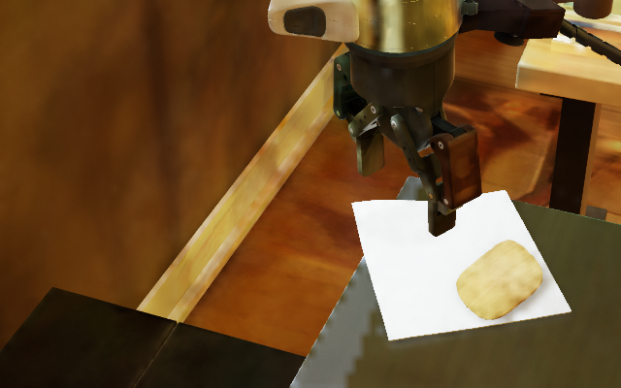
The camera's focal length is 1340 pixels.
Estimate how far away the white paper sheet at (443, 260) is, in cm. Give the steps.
Physical size ≈ 16.4 cm
Edge pixels: (369, 272), (536, 246)
Apparent size = √((536 − 369)² + (272 − 246)²) = 169 px
Depth = focal length × physical size ÷ apparent size = 1340 × 16.4 ÷ 169 = 130.0 cm
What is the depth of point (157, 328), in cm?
161.1
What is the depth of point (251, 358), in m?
1.570
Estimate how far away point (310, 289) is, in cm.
233.3
